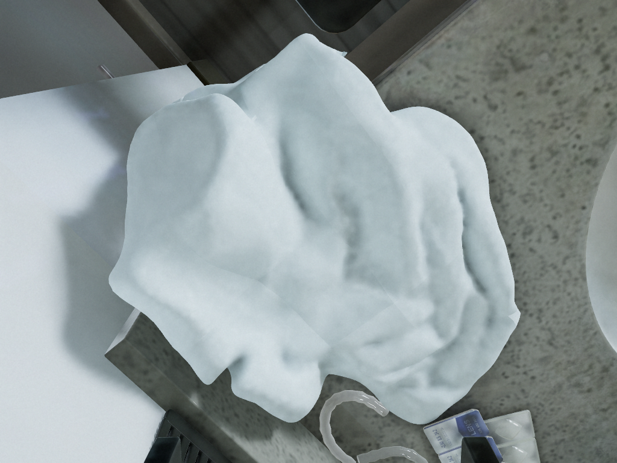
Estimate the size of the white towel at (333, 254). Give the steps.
Real size ~ 28.8 cm
Endpoints: (136, 130), (497, 357)
Size in pixels = sqrt((497 - 136)**2 + (357 - 130)**2) = 426 px
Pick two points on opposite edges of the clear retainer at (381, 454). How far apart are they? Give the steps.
Real size ~ 4.9 cm
Endpoints: (359, 454), (419, 454)
Size in pixels = 419 - 359 = 60 px
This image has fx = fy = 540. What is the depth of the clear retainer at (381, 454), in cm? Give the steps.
Depth = focal length * real size / size in pixels = 540 * 4.9 / 60 = 44.1 cm
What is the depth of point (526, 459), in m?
0.443
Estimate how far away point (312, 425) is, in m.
0.436
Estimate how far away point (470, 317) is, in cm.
37.1
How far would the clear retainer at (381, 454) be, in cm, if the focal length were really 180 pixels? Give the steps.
Depth = focal length * real size / size in pixels = 180 * 4.9 / 60 = 14.7 cm
